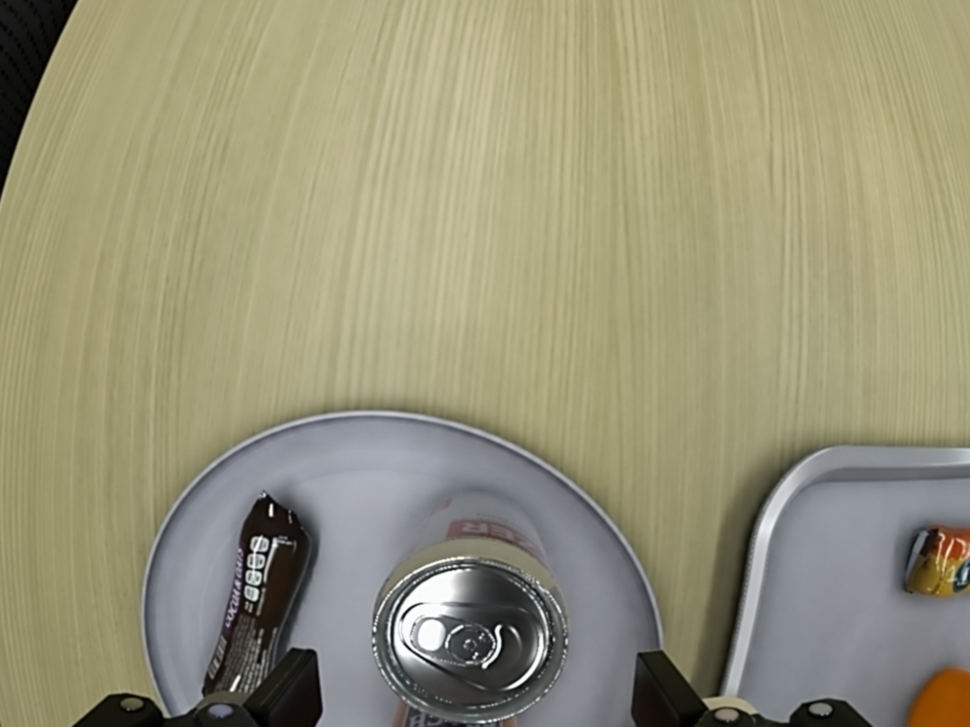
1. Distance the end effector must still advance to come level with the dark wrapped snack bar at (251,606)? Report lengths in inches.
Close to 2.9 inches.
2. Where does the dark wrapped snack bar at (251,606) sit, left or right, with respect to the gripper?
Left, as far as I can tell.
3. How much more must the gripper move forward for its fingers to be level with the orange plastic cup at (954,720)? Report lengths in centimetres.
Looks like 5.7 centimetres.
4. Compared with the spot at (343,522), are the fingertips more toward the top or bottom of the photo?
The fingertips are closer to the bottom edge than the spot at (343,522).
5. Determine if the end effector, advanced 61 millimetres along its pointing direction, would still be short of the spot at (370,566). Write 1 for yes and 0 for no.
1
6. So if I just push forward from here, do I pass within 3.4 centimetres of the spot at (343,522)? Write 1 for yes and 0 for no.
0
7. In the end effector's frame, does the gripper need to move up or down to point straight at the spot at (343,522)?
For pointing at the spot at (343,522), the required vertical shift in the gripper frame is up.
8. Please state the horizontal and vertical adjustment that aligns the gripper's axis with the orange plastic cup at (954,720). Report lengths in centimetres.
Aligning the claw with the orange plastic cup at (954,720) in the tool frame takes 28.3 centimetres to the right and 12.6 centimetres down.
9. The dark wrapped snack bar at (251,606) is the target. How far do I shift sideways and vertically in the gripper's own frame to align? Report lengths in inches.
To center the dark wrapped snack bar at (251,606) on the tool axis, the gripper moves 4.1 inches to the left and 0.6 inches down.
